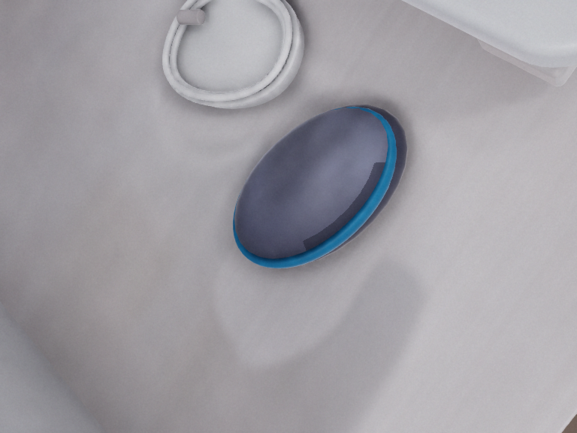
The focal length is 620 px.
The depth of the mouse at pixel (x=343, y=155) is 268 mm.
The depth of the spot at pixel (x=498, y=392) is 259 mm.
The depth of the spot at pixel (x=519, y=223) is 265 mm.
